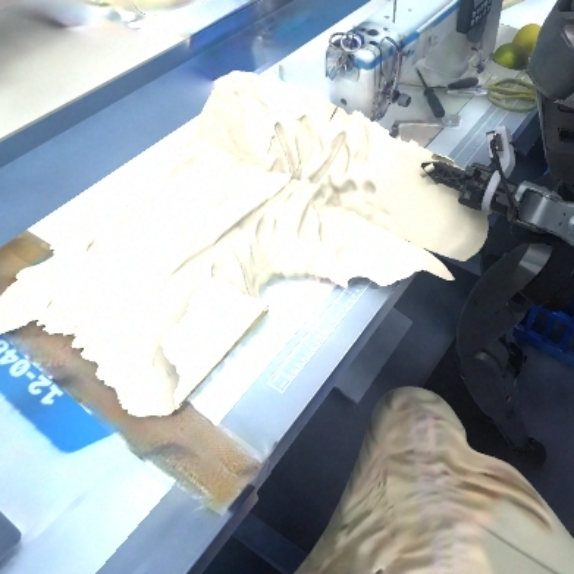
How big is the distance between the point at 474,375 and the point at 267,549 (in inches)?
21.90

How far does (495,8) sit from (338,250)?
2.272ft

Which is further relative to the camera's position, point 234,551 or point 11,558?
point 234,551

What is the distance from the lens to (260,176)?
93.4 centimetres

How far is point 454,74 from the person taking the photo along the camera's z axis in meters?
1.179

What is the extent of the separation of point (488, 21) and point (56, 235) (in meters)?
0.906

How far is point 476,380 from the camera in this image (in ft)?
4.092

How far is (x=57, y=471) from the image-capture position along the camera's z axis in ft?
2.335

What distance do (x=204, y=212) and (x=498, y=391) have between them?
2.470 feet

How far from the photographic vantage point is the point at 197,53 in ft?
4.489

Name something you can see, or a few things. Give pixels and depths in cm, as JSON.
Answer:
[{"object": "cream cloth garment", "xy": [165, 257], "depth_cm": 82.0}]

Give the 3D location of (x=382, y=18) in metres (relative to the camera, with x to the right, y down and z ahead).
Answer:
(0.157, -0.446, 0.916)

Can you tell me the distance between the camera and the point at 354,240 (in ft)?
2.836

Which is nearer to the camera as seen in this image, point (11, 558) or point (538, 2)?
point (11, 558)

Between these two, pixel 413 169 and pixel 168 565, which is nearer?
pixel 168 565

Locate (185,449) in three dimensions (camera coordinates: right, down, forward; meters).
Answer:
(-0.107, 0.175, 0.714)

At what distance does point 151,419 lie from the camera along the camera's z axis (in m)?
0.741

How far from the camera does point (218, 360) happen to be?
766 millimetres
